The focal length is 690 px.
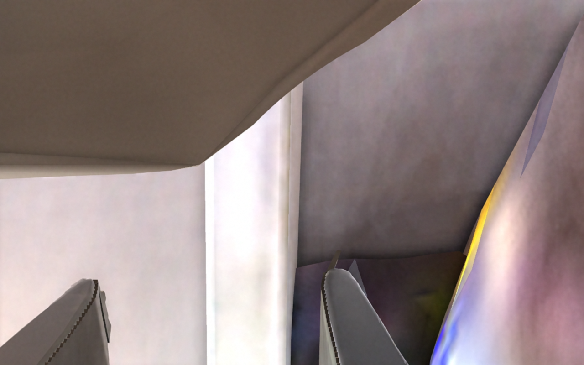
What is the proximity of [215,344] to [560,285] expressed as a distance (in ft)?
0.22

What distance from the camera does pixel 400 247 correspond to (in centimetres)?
15.9

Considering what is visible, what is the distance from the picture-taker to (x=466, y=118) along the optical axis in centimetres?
15.4

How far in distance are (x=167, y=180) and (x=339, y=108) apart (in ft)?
0.14

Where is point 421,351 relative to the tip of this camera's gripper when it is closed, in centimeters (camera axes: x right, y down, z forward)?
(3.9, 1.6, 3.2)

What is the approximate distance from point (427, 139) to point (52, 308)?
0.299 ft

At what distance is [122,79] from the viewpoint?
1.8 cm

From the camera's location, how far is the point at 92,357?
0.330 feet

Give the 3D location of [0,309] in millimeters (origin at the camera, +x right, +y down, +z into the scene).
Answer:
(-71, 31, 169)

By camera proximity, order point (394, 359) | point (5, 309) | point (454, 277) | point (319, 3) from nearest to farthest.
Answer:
1. point (319, 3)
2. point (394, 359)
3. point (454, 277)
4. point (5, 309)

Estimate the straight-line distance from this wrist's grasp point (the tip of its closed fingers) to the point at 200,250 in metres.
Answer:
0.05

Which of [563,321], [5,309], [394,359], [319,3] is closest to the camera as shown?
[319,3]

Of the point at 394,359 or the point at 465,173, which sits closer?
the point at 394,359

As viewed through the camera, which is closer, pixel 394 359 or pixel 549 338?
pixel 394 359

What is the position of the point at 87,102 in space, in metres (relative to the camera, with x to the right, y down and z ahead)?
(-0.005, -0.002, 0.018)

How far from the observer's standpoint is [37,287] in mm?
168

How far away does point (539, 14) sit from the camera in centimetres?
15.0

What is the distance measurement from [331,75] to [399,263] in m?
0.04

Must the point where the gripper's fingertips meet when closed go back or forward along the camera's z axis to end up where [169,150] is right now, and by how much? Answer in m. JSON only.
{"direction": "back", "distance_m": 0.093}

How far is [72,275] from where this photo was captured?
0.546ft

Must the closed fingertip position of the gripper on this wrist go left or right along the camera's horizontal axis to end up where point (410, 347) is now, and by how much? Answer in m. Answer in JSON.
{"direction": "right", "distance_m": 0.037}

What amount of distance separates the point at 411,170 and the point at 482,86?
2.4 centimetres

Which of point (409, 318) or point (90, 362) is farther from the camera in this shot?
point (409, 318)

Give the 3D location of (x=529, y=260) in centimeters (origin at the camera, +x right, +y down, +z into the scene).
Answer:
(3.9, 1.3, 11.5)

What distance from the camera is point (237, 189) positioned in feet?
0.42

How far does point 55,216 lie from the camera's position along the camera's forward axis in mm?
165

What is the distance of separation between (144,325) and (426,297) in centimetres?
6.8
